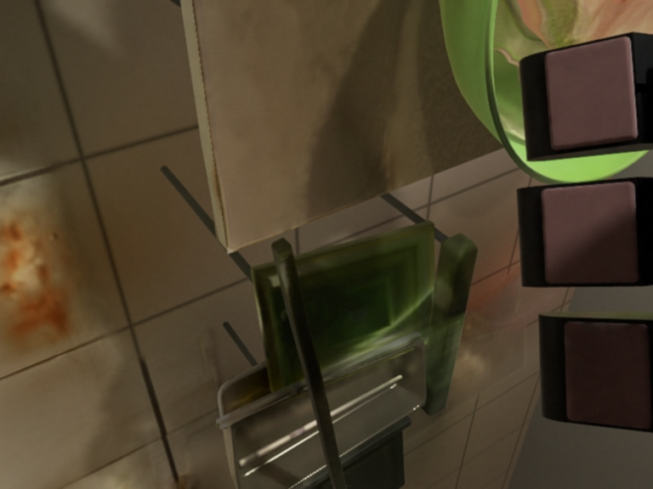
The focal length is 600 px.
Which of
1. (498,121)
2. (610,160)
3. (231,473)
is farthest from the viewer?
(231,473)

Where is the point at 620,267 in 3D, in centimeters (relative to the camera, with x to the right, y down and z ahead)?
(6.9, 0.5, 14.1)

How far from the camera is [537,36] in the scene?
1.467 feet

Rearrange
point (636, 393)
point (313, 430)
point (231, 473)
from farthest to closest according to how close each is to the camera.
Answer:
point (313, 430), point (231, 473), point (636, 393)

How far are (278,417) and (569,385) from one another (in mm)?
1253

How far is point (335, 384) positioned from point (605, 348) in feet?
4.223

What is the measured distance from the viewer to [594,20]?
419 millimetres

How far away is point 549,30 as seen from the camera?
0.425m

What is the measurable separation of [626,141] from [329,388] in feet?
4.259

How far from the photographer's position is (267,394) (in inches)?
46.32

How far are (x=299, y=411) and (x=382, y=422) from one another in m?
0.224

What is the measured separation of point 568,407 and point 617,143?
0.064m

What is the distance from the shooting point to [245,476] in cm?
136.4

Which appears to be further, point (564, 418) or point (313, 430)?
point (313, 430)

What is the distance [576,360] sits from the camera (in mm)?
143

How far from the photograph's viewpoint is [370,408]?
1.488 meters

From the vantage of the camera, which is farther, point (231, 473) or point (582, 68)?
point (231, 473)

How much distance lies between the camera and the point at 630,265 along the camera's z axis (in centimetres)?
14.0

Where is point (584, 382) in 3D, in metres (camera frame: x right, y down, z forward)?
(0.061, 0.033, 0.142)

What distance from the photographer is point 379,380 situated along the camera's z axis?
149.6 cm

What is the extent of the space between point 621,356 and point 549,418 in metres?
0.024

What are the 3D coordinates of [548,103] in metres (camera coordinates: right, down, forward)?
(0.054, -0.034, 0.146)

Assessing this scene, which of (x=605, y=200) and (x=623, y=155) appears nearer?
(x=605, y=200)
